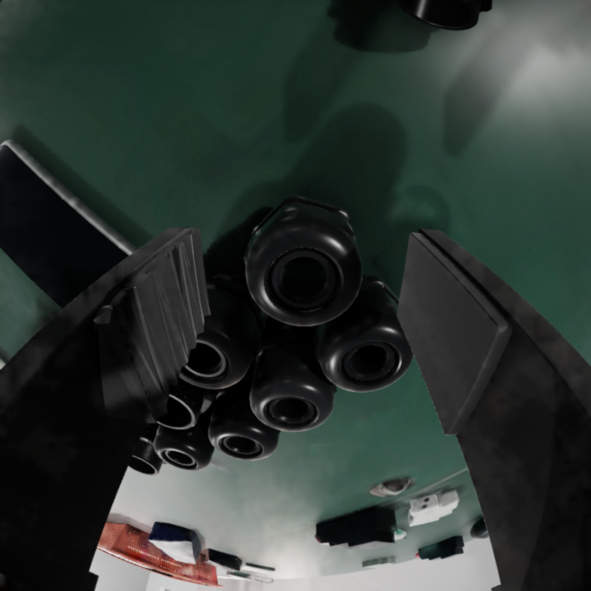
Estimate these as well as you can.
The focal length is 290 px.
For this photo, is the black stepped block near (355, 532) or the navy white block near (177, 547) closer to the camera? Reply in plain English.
It looks like the black stepped block is nearer.
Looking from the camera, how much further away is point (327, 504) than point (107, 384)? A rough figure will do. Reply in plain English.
25 cm behind.
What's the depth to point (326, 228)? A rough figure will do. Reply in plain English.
I'd say 8 cm.
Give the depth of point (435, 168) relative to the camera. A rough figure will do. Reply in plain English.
Point (435, 168) sits about 11 cm away.
